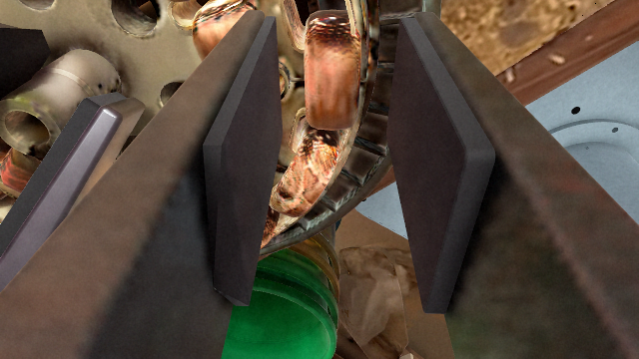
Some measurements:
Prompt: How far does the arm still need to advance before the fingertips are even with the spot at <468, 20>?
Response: 2.9 inches.

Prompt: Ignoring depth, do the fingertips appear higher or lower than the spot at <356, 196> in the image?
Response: Higher.

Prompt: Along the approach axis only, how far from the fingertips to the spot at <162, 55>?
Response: 0.3 inches.

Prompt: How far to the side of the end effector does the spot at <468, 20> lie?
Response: Right by 2.0 inches.

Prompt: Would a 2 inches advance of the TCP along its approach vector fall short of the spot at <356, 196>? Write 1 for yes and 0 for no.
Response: 0

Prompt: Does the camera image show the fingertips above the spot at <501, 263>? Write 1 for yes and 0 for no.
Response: 1.

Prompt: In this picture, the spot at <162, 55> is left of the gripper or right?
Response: Left.

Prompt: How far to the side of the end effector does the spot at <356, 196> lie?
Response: Right by 0.3 inches.

